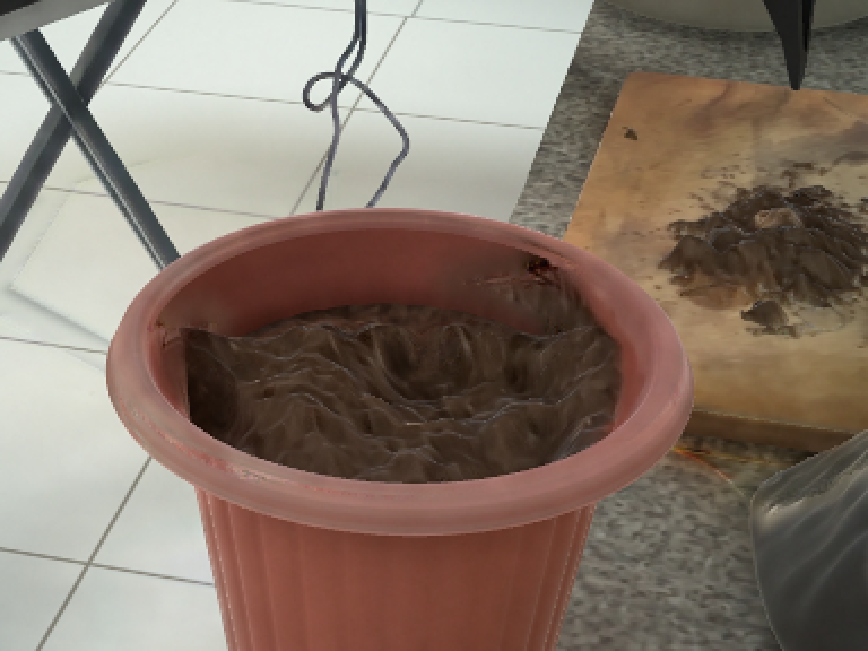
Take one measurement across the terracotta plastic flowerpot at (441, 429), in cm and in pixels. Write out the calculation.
True span ≈ 15.2 cm
Edge pixels: (126, 429), (682, 429)
Span in the image = 682 - 126 = 556 px
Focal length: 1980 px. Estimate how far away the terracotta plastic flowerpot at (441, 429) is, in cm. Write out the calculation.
Depth = focal length · true span / span in the image = 1980 · 15.2 / 556 = 54.1 cm
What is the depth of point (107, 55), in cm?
206.9
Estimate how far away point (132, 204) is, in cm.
213.2
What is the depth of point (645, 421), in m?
0.538
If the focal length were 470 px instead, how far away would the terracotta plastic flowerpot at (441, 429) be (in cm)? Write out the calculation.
Depth = focal length · true span / span in the image = 470 · 15.2 / 556 = 12.8 cm
